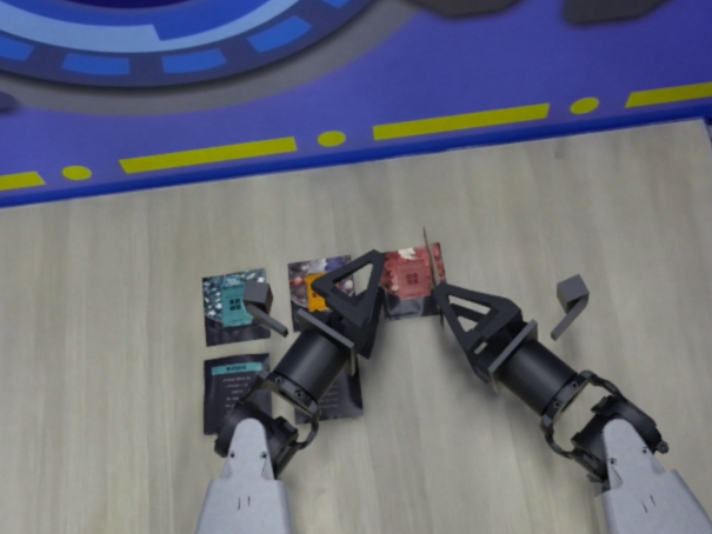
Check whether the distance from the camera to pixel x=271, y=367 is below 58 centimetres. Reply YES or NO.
NO

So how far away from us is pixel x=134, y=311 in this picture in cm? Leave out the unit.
102.1

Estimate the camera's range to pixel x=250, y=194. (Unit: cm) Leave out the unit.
107.1

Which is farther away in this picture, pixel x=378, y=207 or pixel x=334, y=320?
pixel x=378, y=207

